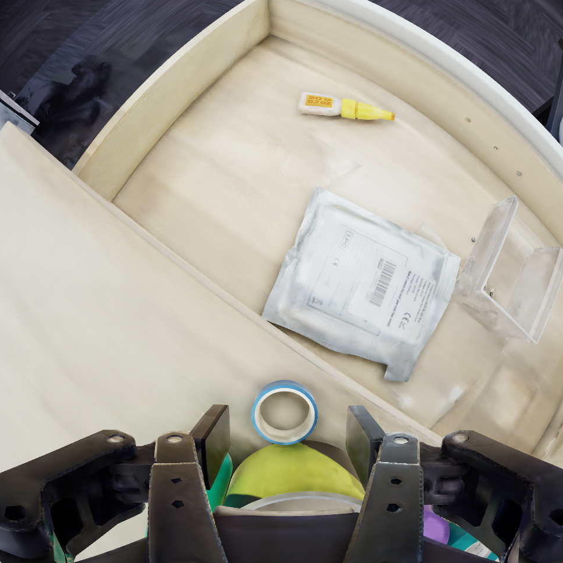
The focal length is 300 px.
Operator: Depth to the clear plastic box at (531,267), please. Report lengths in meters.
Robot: Around 0.294 m.
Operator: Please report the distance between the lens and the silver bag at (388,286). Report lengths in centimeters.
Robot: Around 30.0 cm.
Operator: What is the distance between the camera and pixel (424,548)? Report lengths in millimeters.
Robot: Around 34 mm.
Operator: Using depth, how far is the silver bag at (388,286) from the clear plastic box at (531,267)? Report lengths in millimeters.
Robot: Around 210 mm.
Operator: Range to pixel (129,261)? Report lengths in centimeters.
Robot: Around 16.5 cm.
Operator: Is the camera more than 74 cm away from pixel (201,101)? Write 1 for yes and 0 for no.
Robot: 0
